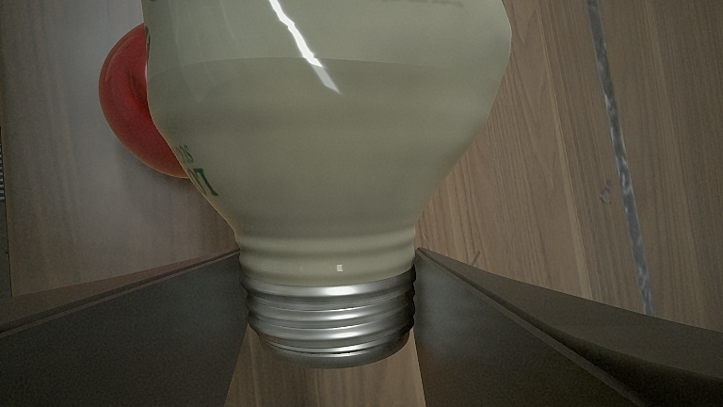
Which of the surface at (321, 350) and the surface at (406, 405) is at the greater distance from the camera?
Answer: the surface at (406, 405)
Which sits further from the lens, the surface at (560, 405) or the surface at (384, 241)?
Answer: the surface at (384, 241)
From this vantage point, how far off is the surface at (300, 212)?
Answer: about 2.6 inches
